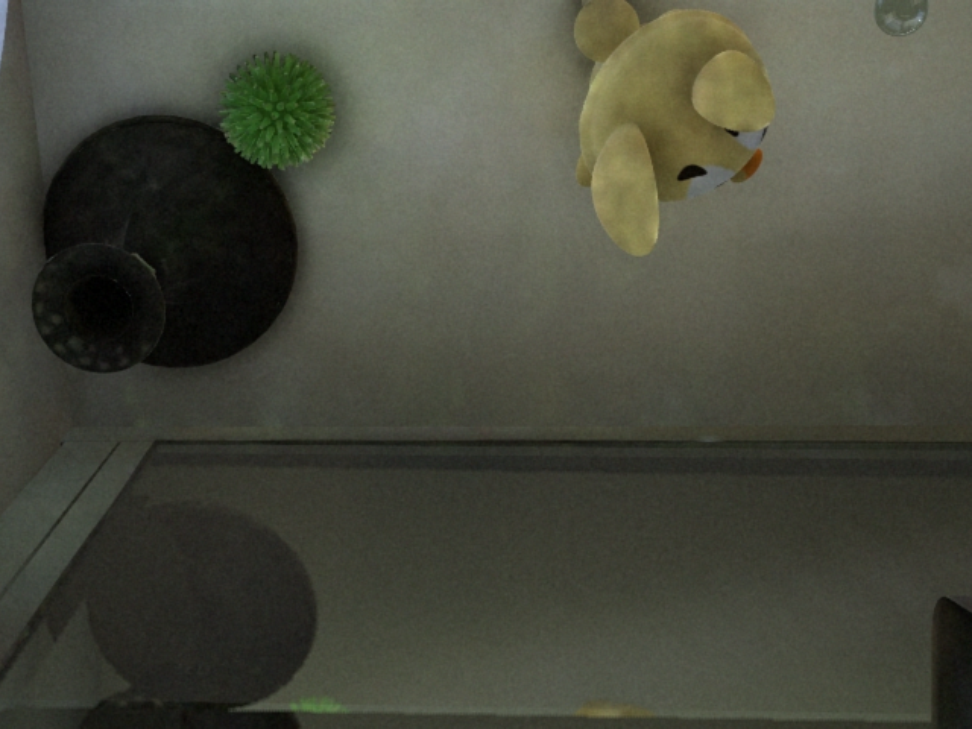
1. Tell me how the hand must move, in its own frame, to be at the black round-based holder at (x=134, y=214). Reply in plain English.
In the end effector's own frame, reaching the black round-based holder at (x=134, y=214) takes a move of 11.5 centimeters left, 6.6 centimeters up and 33.3 centimeters forward.
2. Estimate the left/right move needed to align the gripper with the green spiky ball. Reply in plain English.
Relative to the jaws, the side-to-side position of the green spiky ball is 6.4 centimeters left.
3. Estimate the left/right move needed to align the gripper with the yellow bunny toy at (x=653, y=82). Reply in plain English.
Relative to the jaws, the side-to-side position of the yellow bunny toy is 5.4 centimeters right.
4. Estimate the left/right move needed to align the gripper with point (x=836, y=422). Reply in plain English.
Relative to the jaws, the side-to-side position of point (x=836, y=422) is 14.2 centimeters right.
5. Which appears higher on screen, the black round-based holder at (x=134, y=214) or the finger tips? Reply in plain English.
The black round-based holder at (x=134, y=214) is higher in the image.
